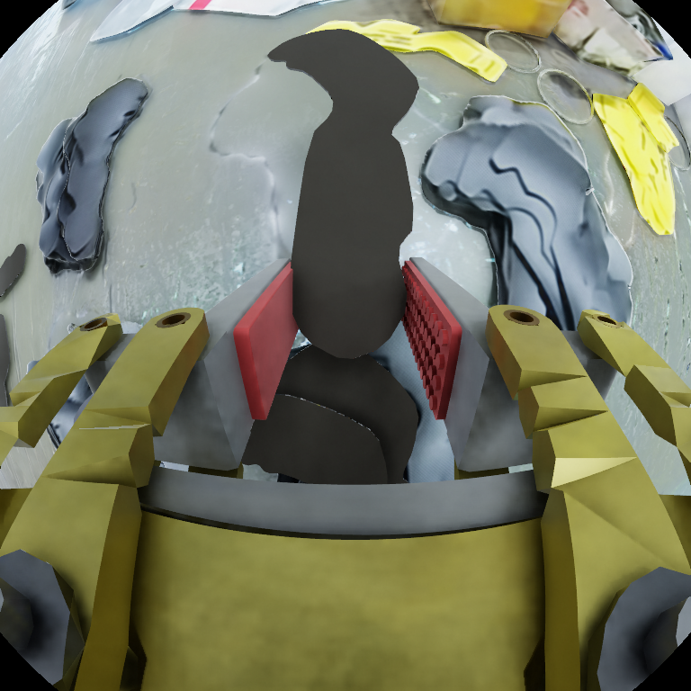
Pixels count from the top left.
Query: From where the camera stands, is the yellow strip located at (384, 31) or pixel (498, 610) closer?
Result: pixel (498, 610)
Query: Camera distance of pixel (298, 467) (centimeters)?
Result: 13.6 centimeters
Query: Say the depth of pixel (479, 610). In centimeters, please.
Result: 1.3 centimeters
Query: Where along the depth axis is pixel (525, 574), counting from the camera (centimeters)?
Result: 1.5 centimeters
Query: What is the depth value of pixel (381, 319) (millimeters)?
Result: 91 millimeters
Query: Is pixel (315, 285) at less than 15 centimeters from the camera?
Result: yes
